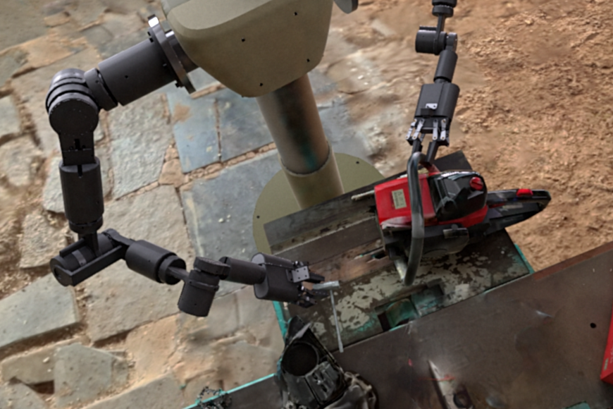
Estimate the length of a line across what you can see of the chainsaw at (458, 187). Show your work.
Physical size ≈ 10.6 cm
Endpoints: (454, 170), (465, 216)
Size in the image = √((465 − 454)² + (216 − 170)²) = 47 px
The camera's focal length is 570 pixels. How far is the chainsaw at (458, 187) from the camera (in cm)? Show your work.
Depth = focal length × physical size / size in the image = 570 × 10.6 / 47 = 128.6 cm
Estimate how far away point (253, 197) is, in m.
2.631
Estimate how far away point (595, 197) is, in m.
2.390
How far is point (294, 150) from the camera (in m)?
1.463
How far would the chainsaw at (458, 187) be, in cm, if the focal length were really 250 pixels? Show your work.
Depth = focal length × physical size / size in the image = 250 × 10.6 / 47 = 56.4 cm
